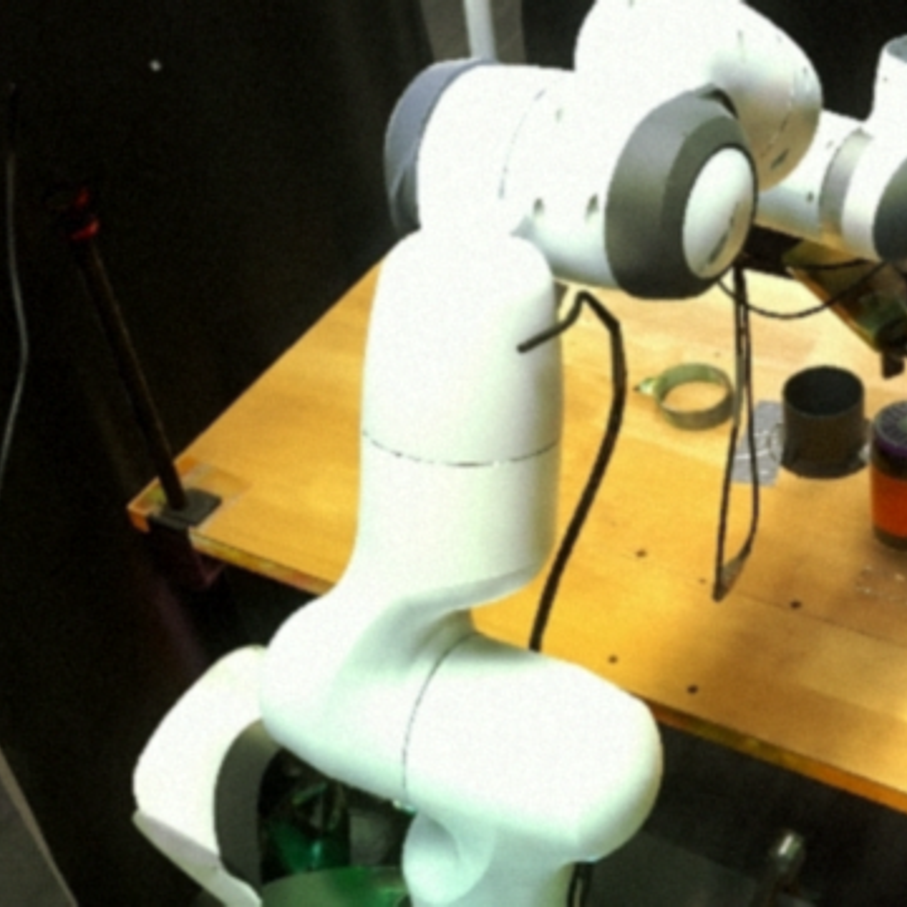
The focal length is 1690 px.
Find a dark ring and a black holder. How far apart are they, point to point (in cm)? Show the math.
Dark ring: pixel (696, 374), depth: about 176.2 cm
Black holder: pixel (817, 409), depth: about 169.6 cm
Gap in the image plane: about 12.3 cm
Depth gap = 176.2 - 169.6 = 6.6 cm
Distance = sqrt(gap in the image plane^2 + depth gap^2) = sqrt(12.3^2 + 6.6^2) = 14.0 cm
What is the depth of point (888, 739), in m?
1.400
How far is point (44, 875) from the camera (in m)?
2.458
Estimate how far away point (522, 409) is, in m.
0.872
